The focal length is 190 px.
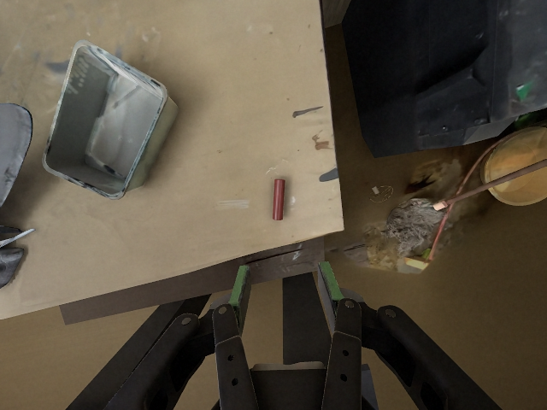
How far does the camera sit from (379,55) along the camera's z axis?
2.187ft

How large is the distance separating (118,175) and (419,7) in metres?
0.79

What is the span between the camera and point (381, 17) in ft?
1.99

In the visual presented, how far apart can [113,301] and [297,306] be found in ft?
2.21

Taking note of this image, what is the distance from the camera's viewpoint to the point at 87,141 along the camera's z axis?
30.3 centimetres

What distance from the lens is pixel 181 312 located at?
0.84 meters

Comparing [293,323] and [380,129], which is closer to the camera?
[293,323]

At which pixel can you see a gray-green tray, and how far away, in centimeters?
(111, 96), 29.3 centimeters

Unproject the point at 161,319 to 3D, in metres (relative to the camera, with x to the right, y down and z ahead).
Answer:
(-0.470, 0.481, 0.790)

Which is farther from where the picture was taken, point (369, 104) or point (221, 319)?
point (369, 104)

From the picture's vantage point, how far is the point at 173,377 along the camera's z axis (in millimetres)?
95

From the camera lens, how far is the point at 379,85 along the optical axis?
0.71 metres

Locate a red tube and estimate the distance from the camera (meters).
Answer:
(279, 199), 0.297 meters

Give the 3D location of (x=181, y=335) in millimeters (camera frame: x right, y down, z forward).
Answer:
(-45, 64, 93)

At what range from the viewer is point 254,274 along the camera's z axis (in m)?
0.64

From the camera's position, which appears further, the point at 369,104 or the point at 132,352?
the point at 369,104

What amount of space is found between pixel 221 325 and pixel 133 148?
0.33 meters

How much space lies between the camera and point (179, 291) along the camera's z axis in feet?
2.19

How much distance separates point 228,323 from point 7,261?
0.52m
